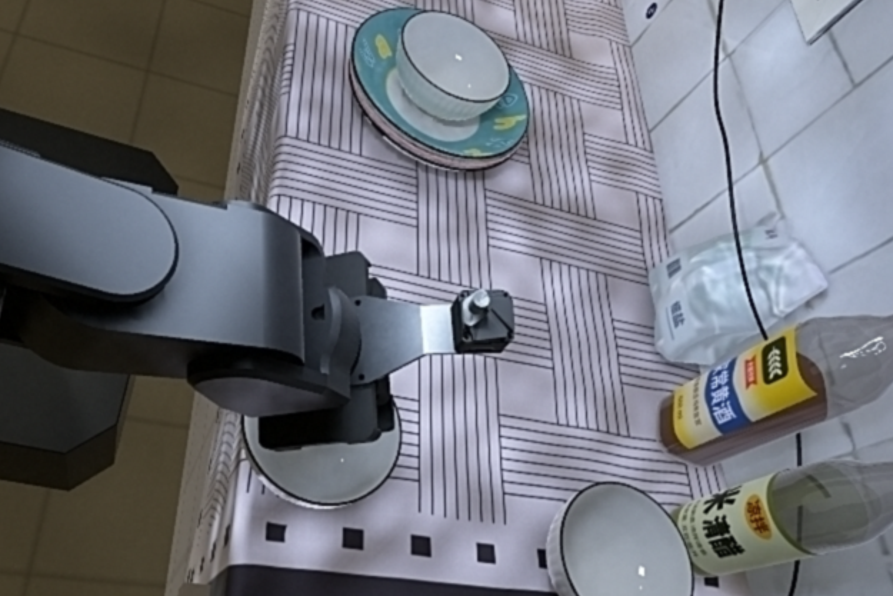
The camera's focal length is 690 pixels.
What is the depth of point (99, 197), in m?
0.231
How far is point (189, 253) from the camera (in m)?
0.256
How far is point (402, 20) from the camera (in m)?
0.717
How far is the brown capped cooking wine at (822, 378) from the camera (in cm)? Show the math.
Physical span ~ 7.6 cm
Opposite edges: (801, 323), (837, 417)
Span in the image = sqrt((837 - 801)**2 + (417 - 323)**2) = 101 px
Depth = focal length * physical span / span in the image = 690 * 7.6 / 101 = 51.9 cm
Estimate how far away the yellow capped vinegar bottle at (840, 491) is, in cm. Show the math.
Physical span ~ 5.9 cm
Opposite edges: (832, 458), (855, 545)
Span in the image = sqrt((855 - 832)**2 + (545 - 458)**2) = 90 px
Depth = focal length * physical span / span in the image = 690 * 5.9 / 90 = 45.2 cm
